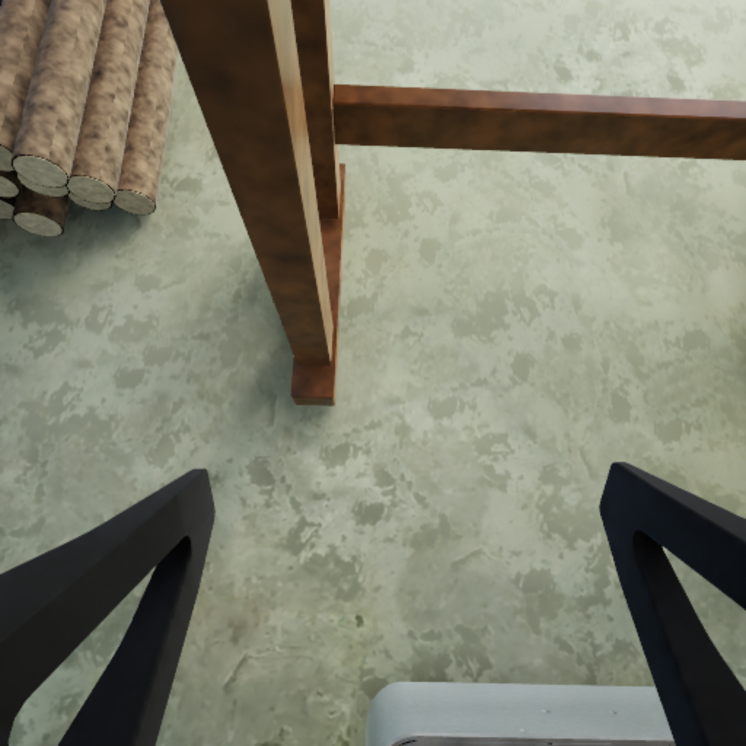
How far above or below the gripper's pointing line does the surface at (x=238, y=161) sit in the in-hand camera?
Up by 3.4 cm.
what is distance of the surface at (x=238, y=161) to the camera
Approximately 37.3 cm.
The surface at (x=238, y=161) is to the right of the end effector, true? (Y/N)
N.
